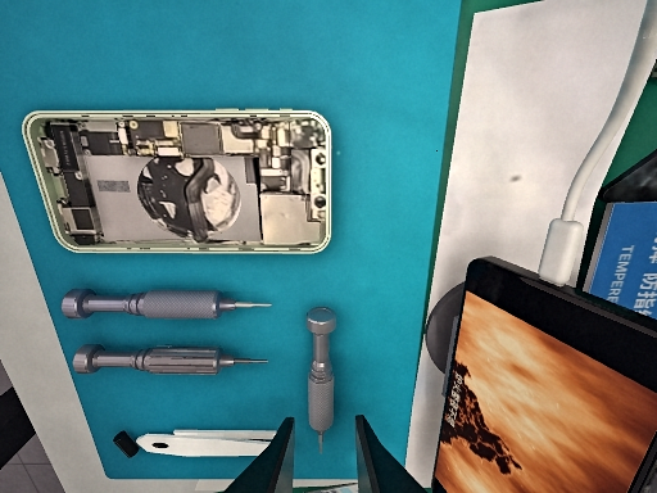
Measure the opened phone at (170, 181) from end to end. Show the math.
Real span: about 14.9 cm
Opposite edges: (37, 181), (332, 181)
Span in the image = 332 - 37 = 295 px
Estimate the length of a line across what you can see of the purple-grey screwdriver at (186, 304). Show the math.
Real span: about 11.1 cm
Opposite edges: (61, 304), (269, 304)
Span in the image = 269 - 61 = 208 px
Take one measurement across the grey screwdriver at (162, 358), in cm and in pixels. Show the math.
Real span: about 11.3 cm
Opposite edges: (73, 358), (268, 360)
Span in the image = sqrt((268 - 73)^2 + (360 - 358)^2) = 195 px
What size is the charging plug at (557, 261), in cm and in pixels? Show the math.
Real span: about 2.4 cm
Opposite edges: (552, 283), (568, 221)
Span in the image = sqrt((568 - 552)^2 + (283 - 221)^2) = 64 px
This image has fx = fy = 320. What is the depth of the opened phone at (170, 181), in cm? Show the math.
Depth = focal length * real span / span in the image = 320 * 14.9 / 295 = 16.2 cm
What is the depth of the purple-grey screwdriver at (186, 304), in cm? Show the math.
Depth = focal length * real span / span in the image = 320 * 11.1 / 208 = 17.1 cm
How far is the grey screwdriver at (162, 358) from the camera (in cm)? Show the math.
Depth = focal length * real span / span in the image = 320 * 11.3 / 195 = 18.5 cm
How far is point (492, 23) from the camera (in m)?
0.139
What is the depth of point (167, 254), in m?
0.179
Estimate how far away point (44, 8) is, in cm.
14.0
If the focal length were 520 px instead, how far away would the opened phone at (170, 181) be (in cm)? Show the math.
Depth = focal length * real span / span in the image = 520 * 14.9 / 295 = 26.3 cm
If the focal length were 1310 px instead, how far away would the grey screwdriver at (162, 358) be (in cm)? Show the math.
Depth = focal length * real span / span in the image = 1310 * 11.3 / 195 = 75.9 cm
